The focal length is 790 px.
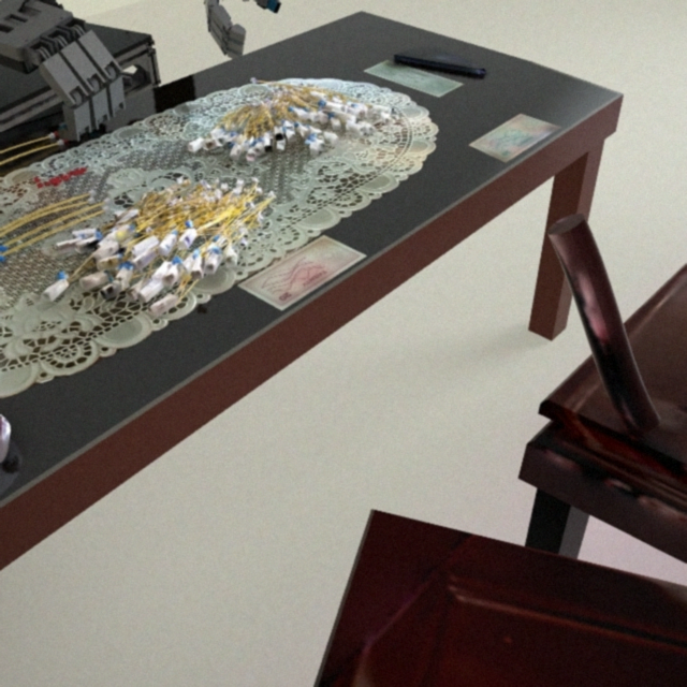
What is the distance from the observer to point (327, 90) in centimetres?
119.6

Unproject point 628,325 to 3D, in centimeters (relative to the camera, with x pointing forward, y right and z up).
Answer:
(96.6, 34.7, 2.2)

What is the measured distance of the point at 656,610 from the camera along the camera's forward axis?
694 millimetres

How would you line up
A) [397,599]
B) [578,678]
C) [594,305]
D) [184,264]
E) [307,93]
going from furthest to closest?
[307,93] → [184,264] → [594,305] → [397,599] → [578,678]

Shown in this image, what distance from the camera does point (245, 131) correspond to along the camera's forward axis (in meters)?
1.083

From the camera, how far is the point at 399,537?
2.498 ft

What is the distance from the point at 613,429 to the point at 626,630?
0.221 meters

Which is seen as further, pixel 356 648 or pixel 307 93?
pixel 307 93

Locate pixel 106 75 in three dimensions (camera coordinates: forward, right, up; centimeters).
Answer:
(104.9, -31.3, 35.4)

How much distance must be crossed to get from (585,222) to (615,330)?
0.365ft

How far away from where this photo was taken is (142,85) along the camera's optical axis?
1.726 meters

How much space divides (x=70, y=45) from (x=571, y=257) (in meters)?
0.698

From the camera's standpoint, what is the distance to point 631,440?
0.822 m

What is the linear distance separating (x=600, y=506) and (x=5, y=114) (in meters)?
1.191

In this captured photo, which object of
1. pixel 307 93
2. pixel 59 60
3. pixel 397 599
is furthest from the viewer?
pixel 307 93

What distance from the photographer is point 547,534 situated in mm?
995

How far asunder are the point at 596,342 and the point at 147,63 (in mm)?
1278

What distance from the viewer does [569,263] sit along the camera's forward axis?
745mm

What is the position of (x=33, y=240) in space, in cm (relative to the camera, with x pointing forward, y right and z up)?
(88.6, -34.6, 11.4)

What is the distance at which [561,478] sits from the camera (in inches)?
33.34

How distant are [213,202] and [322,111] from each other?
274 millimetres

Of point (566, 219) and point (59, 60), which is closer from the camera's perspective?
point (566, 219)
